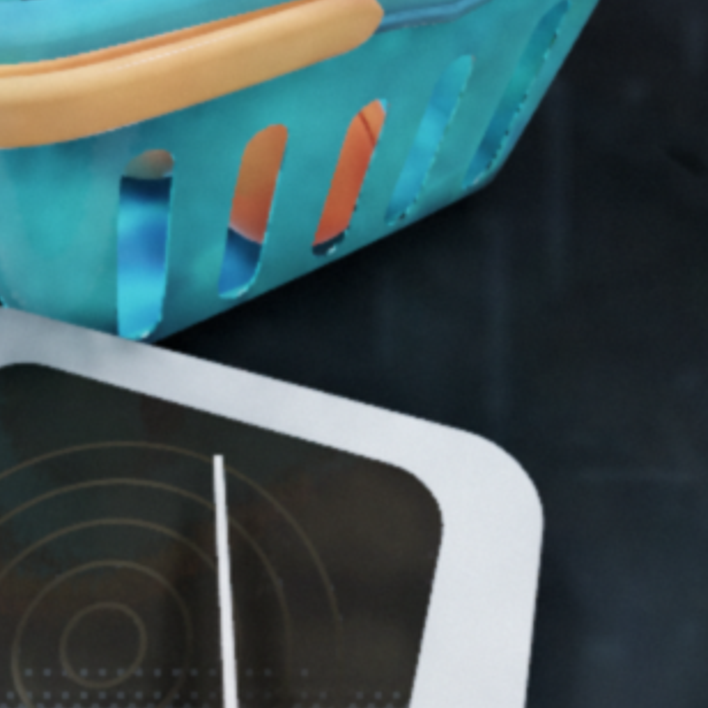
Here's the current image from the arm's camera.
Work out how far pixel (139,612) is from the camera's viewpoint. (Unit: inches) About 6.8 inches
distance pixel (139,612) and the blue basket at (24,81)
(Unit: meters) About 0.102 meters
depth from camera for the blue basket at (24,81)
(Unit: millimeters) About 128 millimeters
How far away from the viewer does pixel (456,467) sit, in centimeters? About 20.2 centimeters
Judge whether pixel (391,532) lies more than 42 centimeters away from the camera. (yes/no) No
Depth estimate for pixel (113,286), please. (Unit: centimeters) About 21.4 centimeters
